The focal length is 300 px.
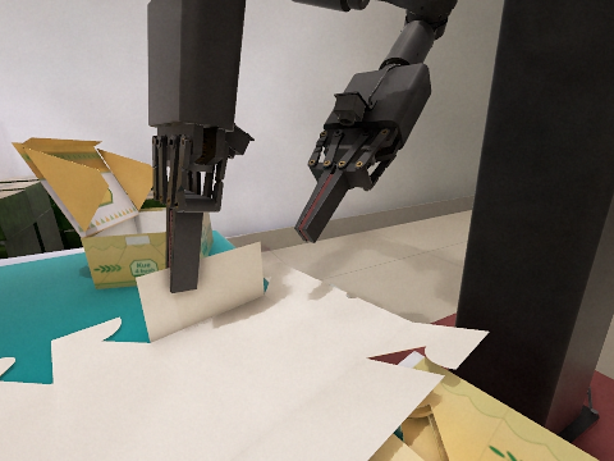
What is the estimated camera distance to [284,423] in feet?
0.588

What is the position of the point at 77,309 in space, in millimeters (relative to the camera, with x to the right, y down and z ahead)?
(-250, 86, 318)

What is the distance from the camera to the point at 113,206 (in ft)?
1.381

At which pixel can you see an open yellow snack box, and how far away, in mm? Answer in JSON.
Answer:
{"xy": [73, 178], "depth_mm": 327}

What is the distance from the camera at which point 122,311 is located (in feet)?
1.022

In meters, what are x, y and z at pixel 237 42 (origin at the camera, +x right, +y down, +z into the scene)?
(-0.049, -0.130, 0.206)

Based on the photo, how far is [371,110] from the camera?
0.320m

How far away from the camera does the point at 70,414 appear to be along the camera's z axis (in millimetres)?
191

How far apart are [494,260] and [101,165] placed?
0.610m

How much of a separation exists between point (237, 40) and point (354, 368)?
248mm

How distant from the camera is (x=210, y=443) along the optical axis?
6.68 inches

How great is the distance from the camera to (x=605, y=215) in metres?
0.351

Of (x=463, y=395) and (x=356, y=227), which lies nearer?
(x=463, y=395)

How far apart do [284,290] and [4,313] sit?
0.991 feet

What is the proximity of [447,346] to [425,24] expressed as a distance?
0.394m

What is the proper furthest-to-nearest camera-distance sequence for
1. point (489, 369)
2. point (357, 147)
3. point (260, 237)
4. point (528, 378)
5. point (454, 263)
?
point (260, 237) > point (454, 263) > point (489, 369) > point (528, 378) > point (357, 147)

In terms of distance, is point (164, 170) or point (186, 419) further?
point (164, 170)

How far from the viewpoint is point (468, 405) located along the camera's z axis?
0.185 metres
